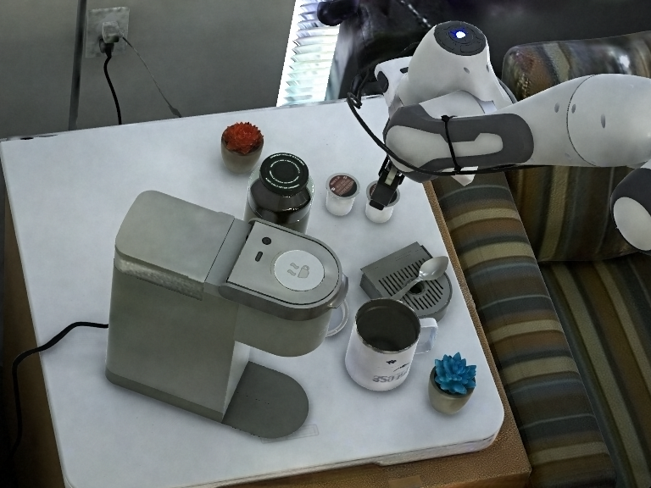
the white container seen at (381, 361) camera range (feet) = 8
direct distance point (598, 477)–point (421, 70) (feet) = 2
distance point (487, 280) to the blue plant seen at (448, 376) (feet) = 1
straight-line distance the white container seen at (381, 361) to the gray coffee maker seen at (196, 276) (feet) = 1
